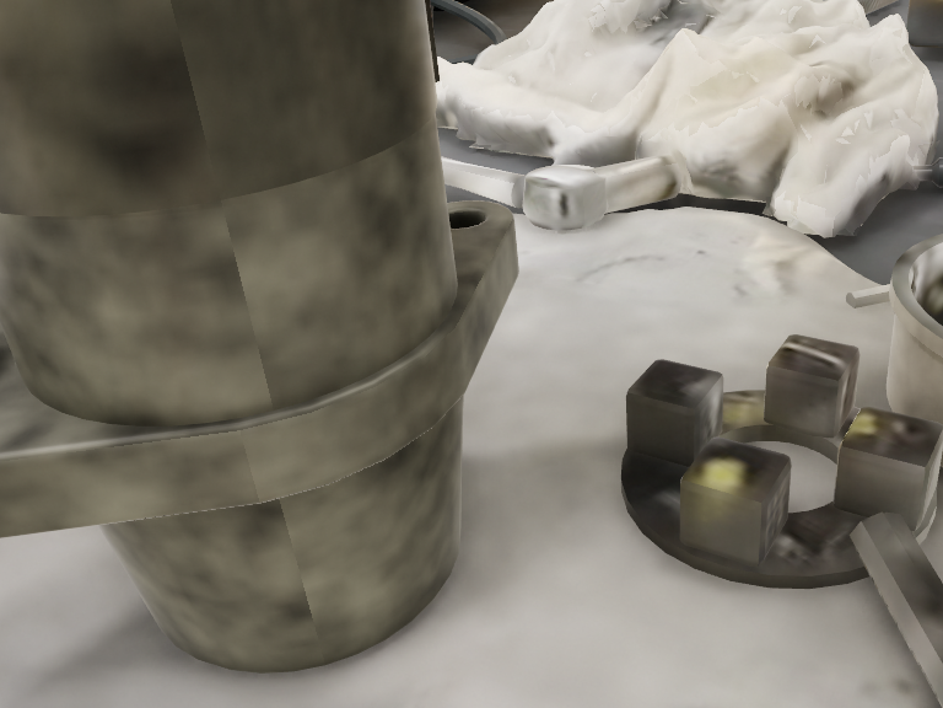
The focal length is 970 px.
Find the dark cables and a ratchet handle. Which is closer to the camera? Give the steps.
Dark cables: pixel (500, 36), depth ≈ 48.5 cm
Ratchet handle: pixel (583, 189), depth ≈ 27.7 cm
Depths: 27.7 < 48.5
Closer to the camera: ratchet handle
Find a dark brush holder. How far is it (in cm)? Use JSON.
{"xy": [726, 518], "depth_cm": 15.0}
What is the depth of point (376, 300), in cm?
12.0
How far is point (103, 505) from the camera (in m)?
0.118
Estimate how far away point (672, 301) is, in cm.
23.9
